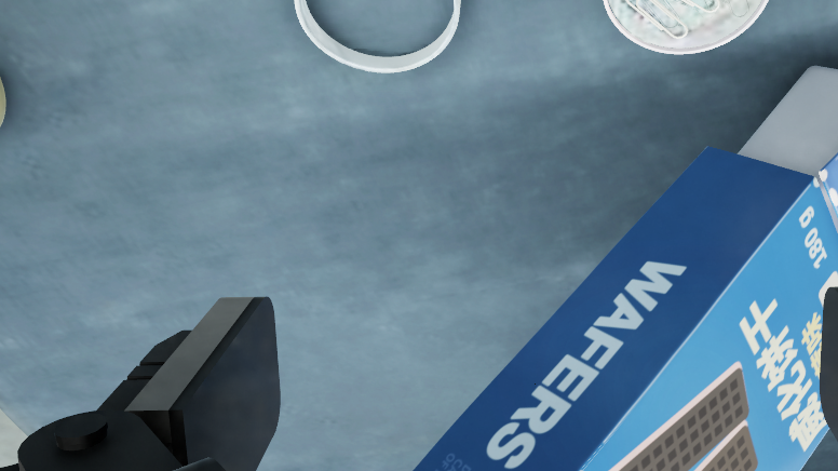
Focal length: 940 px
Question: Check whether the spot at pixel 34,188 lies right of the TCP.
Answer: no

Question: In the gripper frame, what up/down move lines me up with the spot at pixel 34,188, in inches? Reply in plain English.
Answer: The gripper's vertical error to the spot at pixel 34,188, expressed in its own frame, is 1.9 inches down.

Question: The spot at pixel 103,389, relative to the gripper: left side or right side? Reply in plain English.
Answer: Relative to the gripper, the spot at pixel 103,389 is on the left.

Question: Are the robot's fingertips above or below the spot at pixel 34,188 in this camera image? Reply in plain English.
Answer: The robot's fingertips appear below the spot at pixel 34,188 in the camera image.

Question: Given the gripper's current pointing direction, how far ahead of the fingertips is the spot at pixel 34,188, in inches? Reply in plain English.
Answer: To be level with the spot at pixel 34,188, the gripper must still advance 10.4 inches.

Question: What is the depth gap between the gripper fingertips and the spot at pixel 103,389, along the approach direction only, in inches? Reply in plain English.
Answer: Along where the gripper points, the separation between its tips and the spot at pixel 103,389 is 13.2 inches.

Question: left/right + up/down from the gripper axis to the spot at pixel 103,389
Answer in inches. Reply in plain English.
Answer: In the end effector's frame, pointing the fingers straight at the spot at pixel 103,389 calls for a shift of 9.3 inches left and 7.2 inches down.

